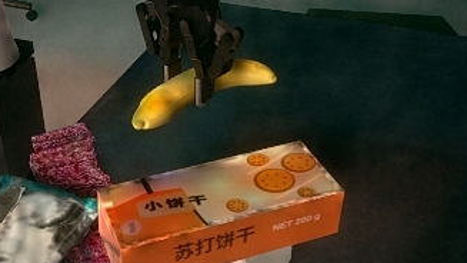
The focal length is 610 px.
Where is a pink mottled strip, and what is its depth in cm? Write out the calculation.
Pixel: (42, 173)
Opposite edges: (35, 174), (96, 160)
Apparent size = √((96 - 35)² + (174 - 160)²) = 63 px
Physical size ≈ 8.9 cm
Distance from the camera = focal length × physical size / apparent size = 610 × 8.9 / 63 = 86.2 cm
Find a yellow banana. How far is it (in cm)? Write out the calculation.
Pixel: (159, 113)
Opposite edges: (156, 87), (176, 114)
Apparent size = √((176 - 156)² + (114 - 87)²) = 34 px
Physical size ≈ 3.7 cm
Distance from the camera = focal length × physical size / apparent size = 610 × 3.7 / 34 = 66.4 cm
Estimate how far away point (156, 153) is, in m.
0.915
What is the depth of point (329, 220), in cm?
60.6
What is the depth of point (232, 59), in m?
0.641
